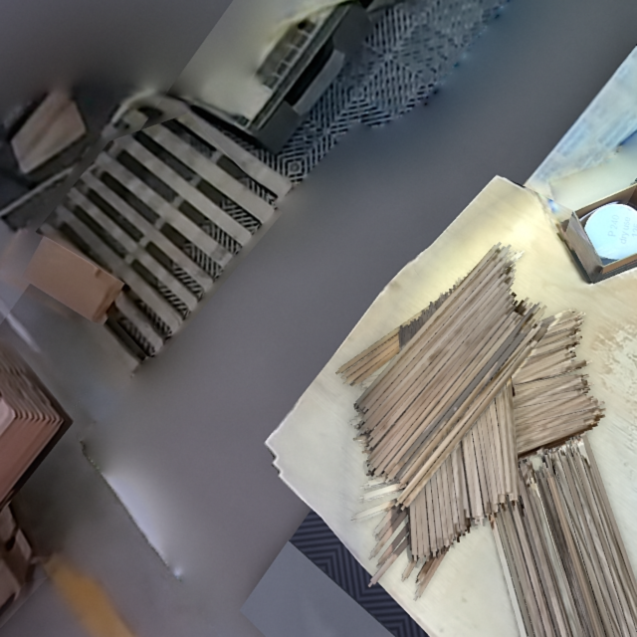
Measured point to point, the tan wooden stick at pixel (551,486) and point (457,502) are 18.0 cm apart.
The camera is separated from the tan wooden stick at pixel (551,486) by 108.1 cm.
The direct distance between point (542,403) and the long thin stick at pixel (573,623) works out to 39.6 cm.
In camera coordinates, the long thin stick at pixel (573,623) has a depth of 103.0 cm.
